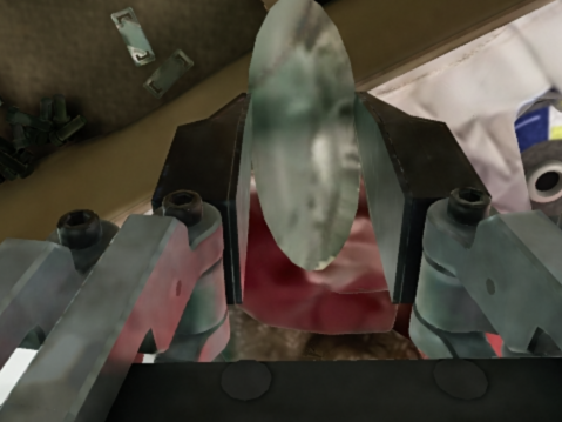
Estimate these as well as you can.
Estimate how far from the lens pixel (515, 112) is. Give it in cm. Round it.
30 centimeters from the camera.
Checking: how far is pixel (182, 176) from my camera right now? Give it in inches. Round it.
3 inches, roughly.
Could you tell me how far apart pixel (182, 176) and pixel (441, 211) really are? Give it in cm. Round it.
It's about 4 centimeters.
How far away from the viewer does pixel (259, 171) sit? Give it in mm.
The camera is 138 millimeters from pixel (259, 171).
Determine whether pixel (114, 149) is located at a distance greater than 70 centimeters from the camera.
No.
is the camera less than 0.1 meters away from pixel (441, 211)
Yes.
